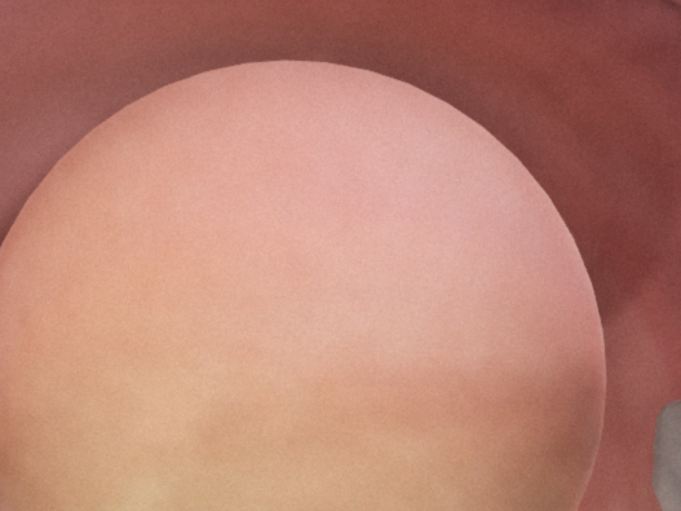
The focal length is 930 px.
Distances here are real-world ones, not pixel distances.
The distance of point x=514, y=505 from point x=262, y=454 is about 2.6 cm.
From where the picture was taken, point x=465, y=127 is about 9.8 cm away.
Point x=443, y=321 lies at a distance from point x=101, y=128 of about 4.3 cm.
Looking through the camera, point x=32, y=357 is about 8.5 cm away.
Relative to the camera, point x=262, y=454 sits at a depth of 8.3 cm.
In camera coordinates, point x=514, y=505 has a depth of 9.0 cm.
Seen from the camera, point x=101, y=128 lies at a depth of 9.9 cm.
